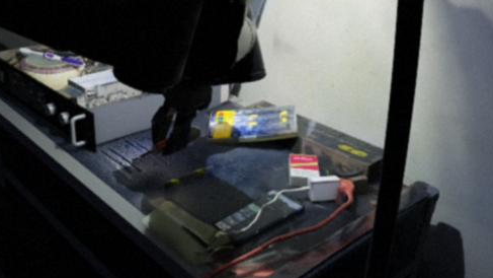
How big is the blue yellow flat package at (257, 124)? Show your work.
Real size ≈ 19.6 cm
Edge pixels: (208, 129), (296, 121)
Size in the image = √((296 - 208)² + (129 - 121)²) = 88 px
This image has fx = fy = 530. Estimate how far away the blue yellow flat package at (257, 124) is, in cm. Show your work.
Distance from the camera = focal length × real size / size in the image = 530 × 19.6 / 88 = 118.0 cm
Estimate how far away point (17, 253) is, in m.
1.478
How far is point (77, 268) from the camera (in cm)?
116.0
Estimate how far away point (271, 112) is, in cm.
120.4
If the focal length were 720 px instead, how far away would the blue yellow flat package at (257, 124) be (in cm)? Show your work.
Distance from the camera = focal length × real size / size in the image = 720 × 19.6 / 88 = 160.4 cm
